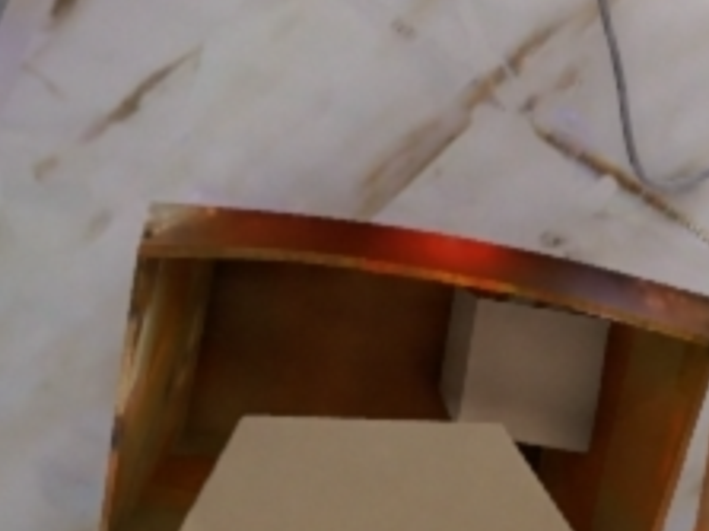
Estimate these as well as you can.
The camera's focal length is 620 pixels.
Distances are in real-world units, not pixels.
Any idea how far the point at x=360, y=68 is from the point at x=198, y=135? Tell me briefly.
About 9.7 centimeters, straight-line.
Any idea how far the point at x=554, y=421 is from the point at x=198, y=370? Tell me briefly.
About 18.3 centimeters, straight-line.
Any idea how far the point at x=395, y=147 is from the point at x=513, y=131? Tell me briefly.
About 6.6 centimeters, straight-line.
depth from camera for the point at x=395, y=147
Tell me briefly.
Close to 33.6 centimeters.
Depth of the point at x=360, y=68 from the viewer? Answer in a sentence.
It's about 33.1 centimeters away.
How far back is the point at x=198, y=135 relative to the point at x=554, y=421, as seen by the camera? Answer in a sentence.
The gap is 4.9 centimeters.
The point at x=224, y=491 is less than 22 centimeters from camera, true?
Yep.
